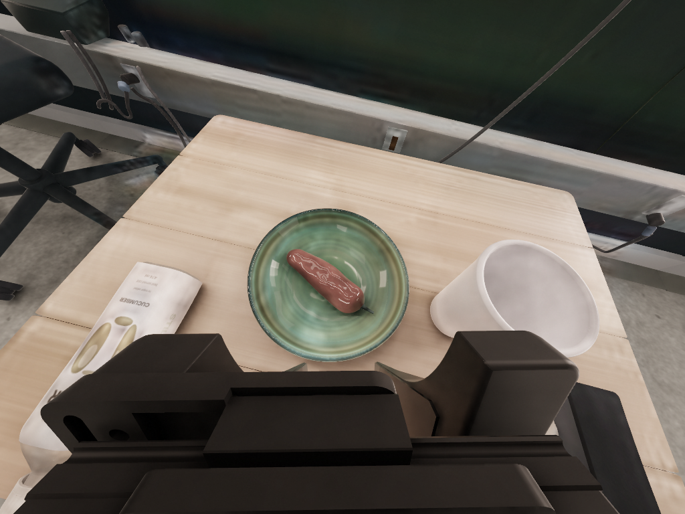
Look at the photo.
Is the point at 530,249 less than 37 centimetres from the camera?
Yep.

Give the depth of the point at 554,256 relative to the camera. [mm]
Approx. 189 millimetres.

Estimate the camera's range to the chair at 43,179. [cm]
Approx. 66.0 centimetres.

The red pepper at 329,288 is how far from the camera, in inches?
Approx. 9.9 inches.

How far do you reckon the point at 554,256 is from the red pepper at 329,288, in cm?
Approx. 23.1 centimetres.

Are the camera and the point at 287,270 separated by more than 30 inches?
Nope.

